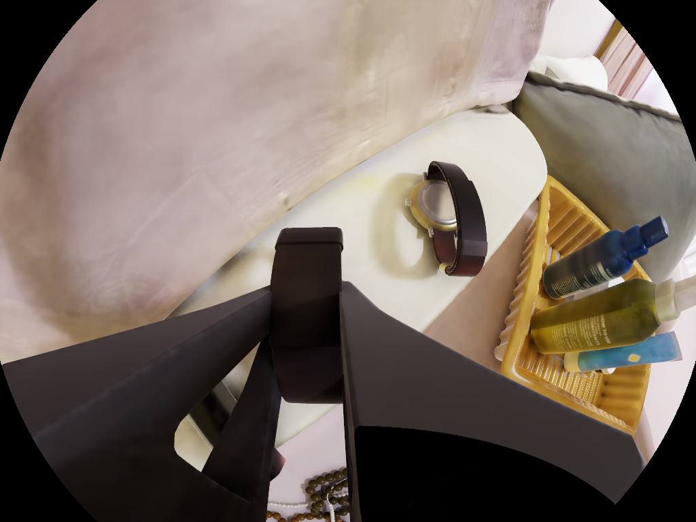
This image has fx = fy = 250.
**Has the dark watch at column 315, row 265 got more than 10 centimetres of space between it and the camera? Answer in JSON.**
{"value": false}

**Tell me the distance between the camera and the green spray bottle at column 586, row 315. I need it in cm. Answer in JSON.**
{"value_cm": 12.6}

**Can you tell me which is farther away, the point at column 193, row 272 or the blue spray bottle at column 583, row 270? Answer in JSON.**
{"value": "blue spray bottle at column 583, row 270"}

**For this image, determine the depth of the dark bead necklace at column 323, row 495. I need it in cm. Answer in JSON.**
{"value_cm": 14.0}

